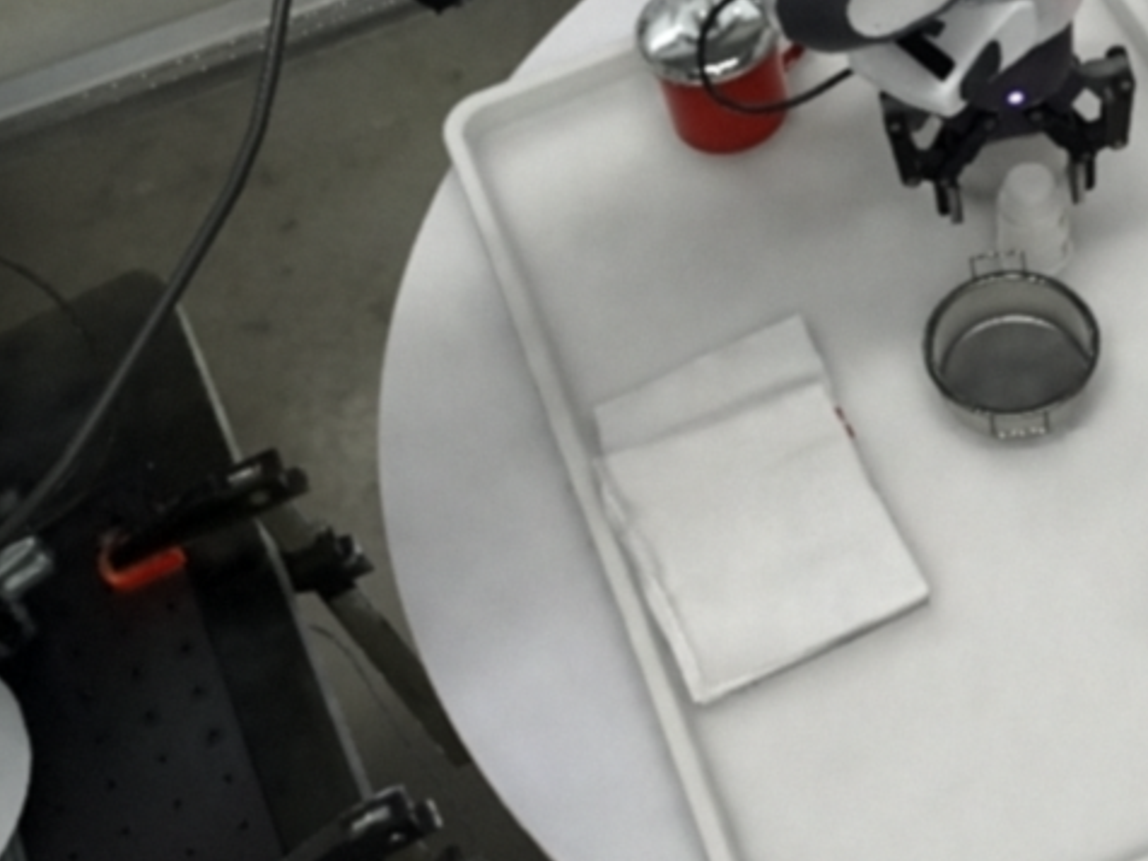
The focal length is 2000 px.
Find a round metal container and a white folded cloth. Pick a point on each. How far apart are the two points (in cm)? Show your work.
Round metal container: at (1018, 370), depth ≈ 115.3 cm
White folded cloth: at (753, 452), depth ≈ 112.5 cm
Offset across the image ≈ 16.0 cm
Depth offset = 115.3 - 112.5 = 2.8 cm
Distance = √(offset across the image² + depth offset²) = √(16.0² + 2.8²) = 16.2 cm
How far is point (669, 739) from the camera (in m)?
1.03
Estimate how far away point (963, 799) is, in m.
1.01
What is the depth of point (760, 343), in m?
1.19
